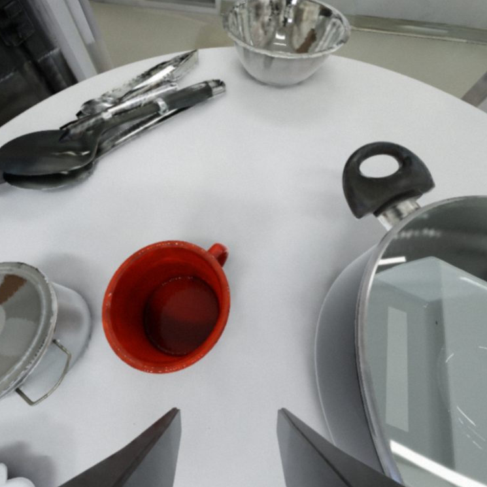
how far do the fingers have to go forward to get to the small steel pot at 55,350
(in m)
About 0.089 m
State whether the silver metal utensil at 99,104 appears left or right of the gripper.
Left
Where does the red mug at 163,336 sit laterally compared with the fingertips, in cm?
6.1 cm to the left
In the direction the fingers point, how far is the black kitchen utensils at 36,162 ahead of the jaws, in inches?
About 9.9 in
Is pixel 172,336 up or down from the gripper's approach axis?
Down
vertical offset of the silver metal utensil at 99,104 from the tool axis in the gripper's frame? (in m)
0.152 m up
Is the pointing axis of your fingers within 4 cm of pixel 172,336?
Nope
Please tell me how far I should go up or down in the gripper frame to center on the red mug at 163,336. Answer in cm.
8.3 cm down
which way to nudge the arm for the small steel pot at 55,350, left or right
Left
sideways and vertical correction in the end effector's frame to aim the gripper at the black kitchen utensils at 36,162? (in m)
0.240 m to the left; 0.072 m up
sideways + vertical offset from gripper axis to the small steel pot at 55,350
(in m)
0.133 m to the left; 0.057 m down
